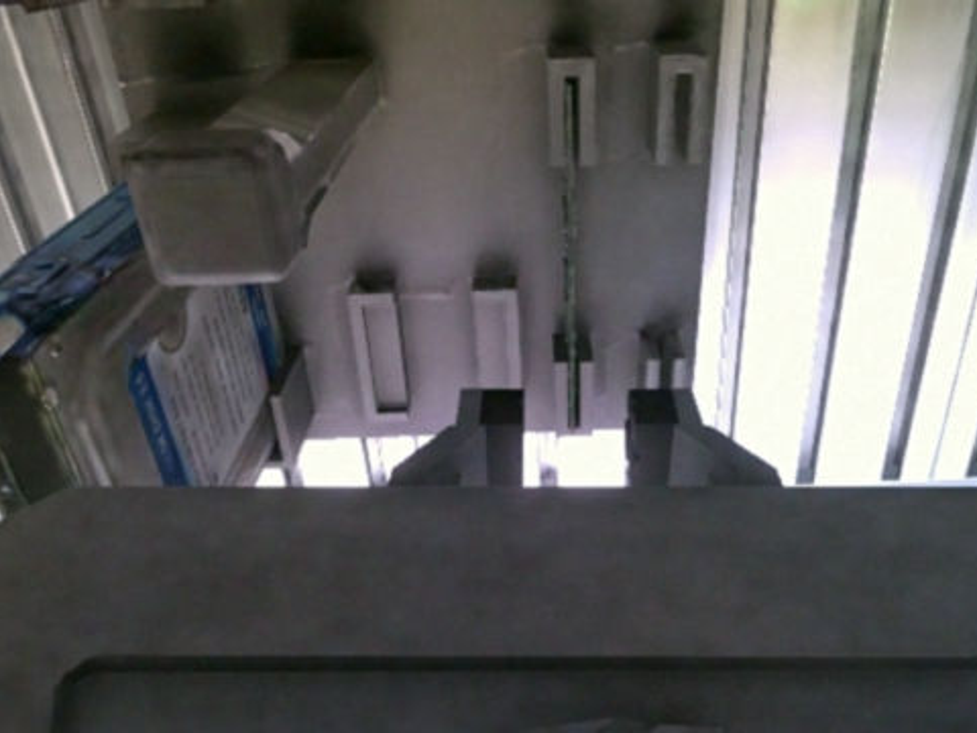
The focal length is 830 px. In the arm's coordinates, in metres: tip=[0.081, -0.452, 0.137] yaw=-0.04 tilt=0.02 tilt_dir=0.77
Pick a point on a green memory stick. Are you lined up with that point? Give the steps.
Green memory stick: pixel (568, 127)
Spot straight below the gripper: (555, 212)
Offset right in the picture ≈ 0.003 m
Offset up in the picture ≈ 0.040 m
Picture right, in the arm's axes = (cos(yaw), sin(yaw)) = (cos(-0.04), sin(-0.04)) = (0.999, -0.040)
Picture up, in the arm's axes = (-sin(yaw), cos(yaw)) = (0.040, 0.999)
Move = offset right · picture right + offset up · picture up = 0.003 · (0.999, -0.040) + 0.040 · (0.040, 0.999) = (0.005, 0.040) m
Goal = tip + move = (0.081, -0.452) + (0.005, 0.040) = (0.086, -0.412) m
Length of the move = √(0.005² + 0.040²) = 0.040 m
Lined up (within 0.02 m)? 0.040 ≥ 0.02, so no
